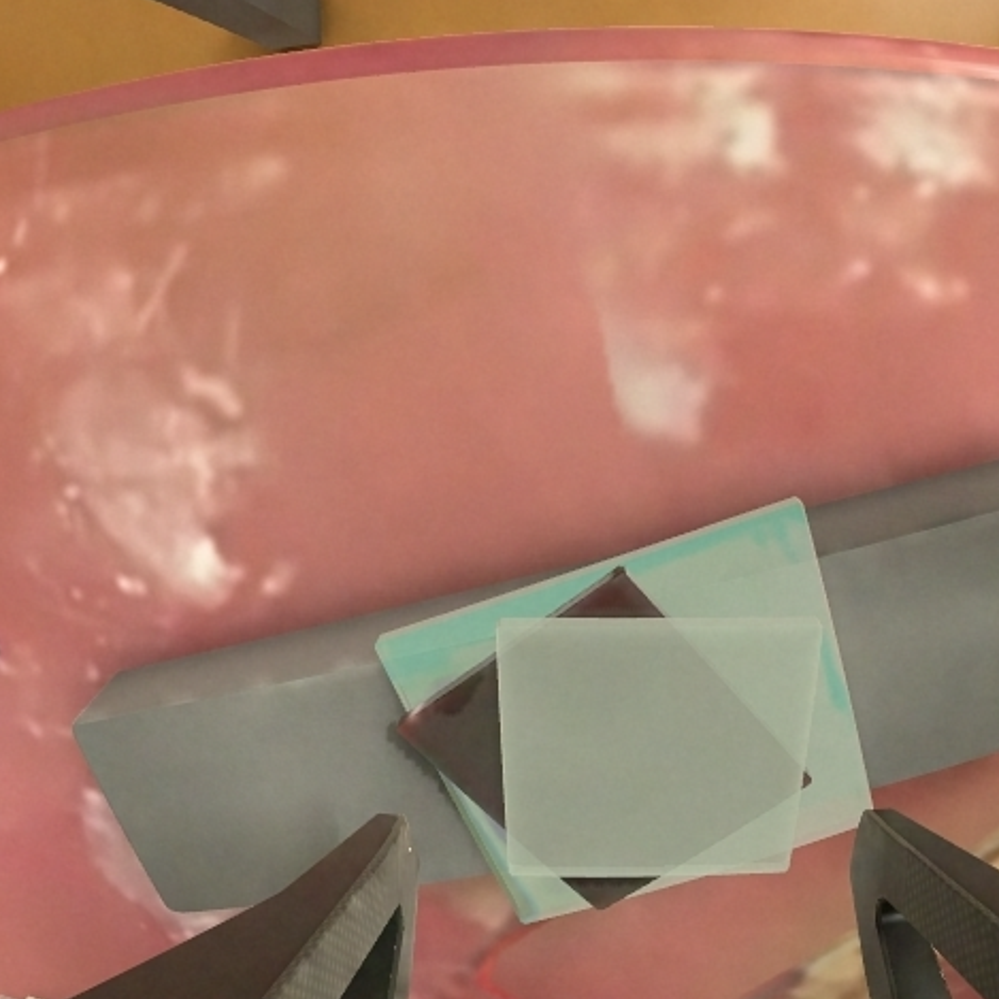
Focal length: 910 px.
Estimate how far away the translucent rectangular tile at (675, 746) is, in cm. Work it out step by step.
True span ≈ 5.2 cm
Edges: (500, 748), (806, 746)
Span in the image = √((806 - 500)² + (748 - 746)²) = 306 px
Depth = focal length × true span / span in the image = 910 × 5.2 / 306 = 15.5 cm
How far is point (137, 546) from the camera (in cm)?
17.2
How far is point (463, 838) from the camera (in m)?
0.17
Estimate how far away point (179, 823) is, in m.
0.17
